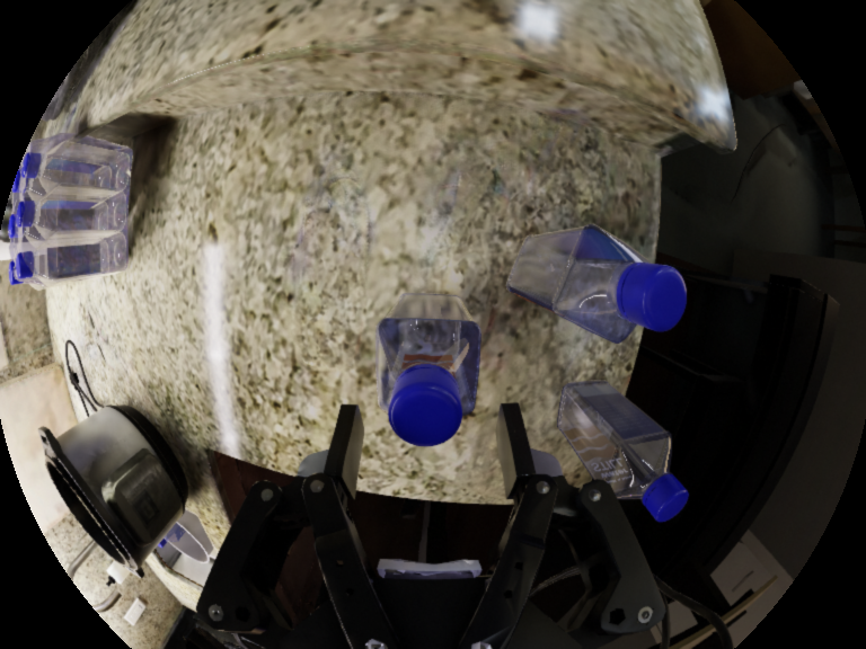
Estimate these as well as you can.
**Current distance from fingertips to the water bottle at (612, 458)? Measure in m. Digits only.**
0.168

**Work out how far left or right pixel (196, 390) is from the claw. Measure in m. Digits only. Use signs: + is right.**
-0.320

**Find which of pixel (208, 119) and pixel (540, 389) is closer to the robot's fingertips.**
pixel (540, 389)

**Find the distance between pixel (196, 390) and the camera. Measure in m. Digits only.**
0.322

